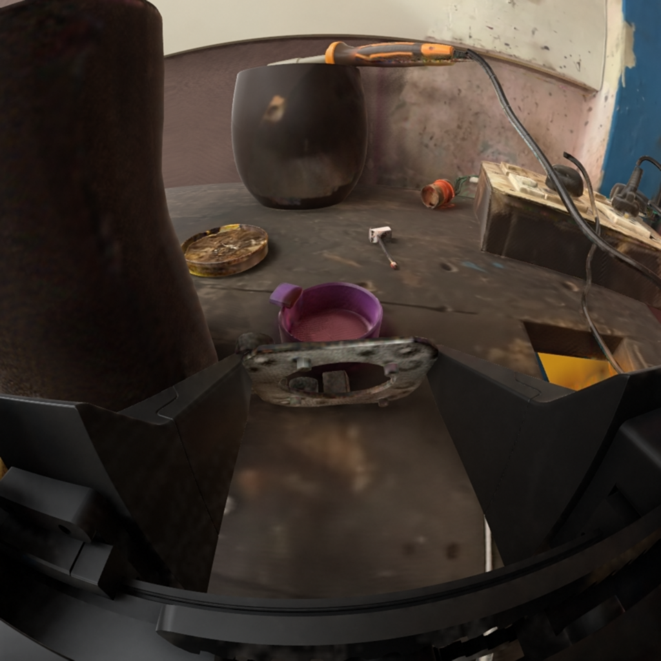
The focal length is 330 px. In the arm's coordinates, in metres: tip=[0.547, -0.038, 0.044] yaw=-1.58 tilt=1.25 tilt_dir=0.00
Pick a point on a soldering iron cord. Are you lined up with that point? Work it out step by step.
Soldering iron cord: at (524, 134)
Where the gripper would land if lowered vertically: (336, 428)
Offset right in the image ≈ 0.154 m
Offset up in the image ≈ 0.156 m
Image right, in the arm's axes = (cos(yaw), sin(yaw)) = (cos(-1.58), sin(-1.58)) = (-0.009, -1.000)
Image up, in the arm's axes = (-sin(yaw), cos(yaw)) = (1.000, -0.009)
Move = offset right × image right + offset up × image up = 0.154 × (-0.009, -1.000) + 0.156 × (1.000, -0.009) = (0.155, -0.155) m
Target = tip + move = (0.547, -0.038) + (0.155, -0.155) = (0.702, -0.193) m
Length of the move = √(0.155² + (-0.155)²) = 0.219 m
Lined up (within 0.02 m)? 0.219 ≥ 0.02, so no
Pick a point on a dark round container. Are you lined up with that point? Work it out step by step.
Dark round container: at (321, 150)
Where the gripper would land if lowered vertically: (336, 428)
Offset right in the image ≈ 0.003 m
Offset up in the image ≈ 0.245 m
Image right, in the arm's axes = (cos(yaw), sin(yaw)) = (cos(-1.58), sin(-1.58)) = (-0.009, -1.000)
Image up, in the arm's axes = (-sin(yaw), cos(yaw)) = (1.000, -0.009)
Move = offset right × image right + offset up × image up = 0.003 × (-0.009, -1.000) + 0.245 × (1.000, -0.009) = (0.245, -0.005) m
Target = tip + move = (0.547, -0.038) + (0.245, -0.005) = (0.792, -0.043) m
Length of the move = √(0.245² + (-0.005)²) = 0.245 m
Lined up (within 0.02 m)? 0.245 ≥ 0.02, so no
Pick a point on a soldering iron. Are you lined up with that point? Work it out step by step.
Soldering iron: at (391, 55)
Where the gripper would land if lowered vertically: (336, 428)
Offset right in the image ≈ 0.069 m
Offset up in the image ≈ 0.261 m
Image right, in the arm's axes = (cos(yaw), sin(yaw)) = (cos(-1.58), sin(-1.58)) = (-0.009, -1.000)
Image up, in the arm's axes = (-sin(yaw), cos(yaw)) = (1.000, -0.009)
Move = offset right × image right + offset up × image up = 0.069 × (-0.009, -1.000) + 0.261 × (1.000, -0.009) = (0.260, -0.071) m
Target = tip + move = (0.547, -0.038) + (0.260, -0.071) = (0.807, -0.109) m
Length of the move = √(0.260² + (-0.071)²) = 0.270 m
Lined up (within 0.02 m)? 0.270 ≥ 0.02, so no
